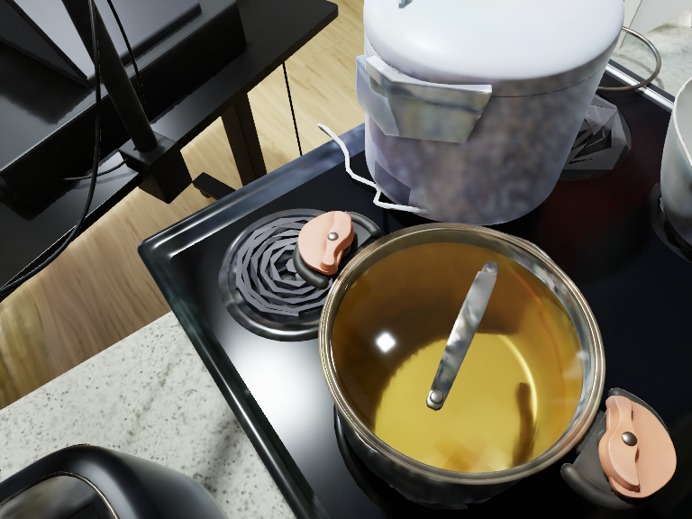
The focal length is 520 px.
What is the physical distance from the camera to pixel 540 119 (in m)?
0.487

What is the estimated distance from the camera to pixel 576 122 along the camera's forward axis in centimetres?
52.8

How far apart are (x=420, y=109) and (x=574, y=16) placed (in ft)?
0.505

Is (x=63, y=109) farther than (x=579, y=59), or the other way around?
(x=63, y=109)

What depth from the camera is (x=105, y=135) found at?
80.4 cm

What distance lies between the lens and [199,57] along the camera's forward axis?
88.6 cm

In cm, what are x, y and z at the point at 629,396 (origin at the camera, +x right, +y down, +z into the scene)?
(20.9, 10.1, 38.3)

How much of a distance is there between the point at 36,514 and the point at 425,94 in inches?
17.93

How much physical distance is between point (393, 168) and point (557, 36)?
214 millimetres

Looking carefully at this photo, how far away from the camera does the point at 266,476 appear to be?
54.7cm

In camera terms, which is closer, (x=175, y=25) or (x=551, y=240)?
(x=551, y=240)

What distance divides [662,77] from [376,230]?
0.700 meters

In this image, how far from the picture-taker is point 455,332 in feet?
1.211

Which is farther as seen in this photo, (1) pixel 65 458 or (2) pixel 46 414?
(2) pixel 46 414

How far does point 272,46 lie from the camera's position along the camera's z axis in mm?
966

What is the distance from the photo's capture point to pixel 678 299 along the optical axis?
59.3 centimetres

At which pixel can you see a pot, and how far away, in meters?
(614, 443), 0.350 meters

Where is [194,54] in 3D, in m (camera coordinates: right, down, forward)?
(-0.256, -0.346, 0.874)
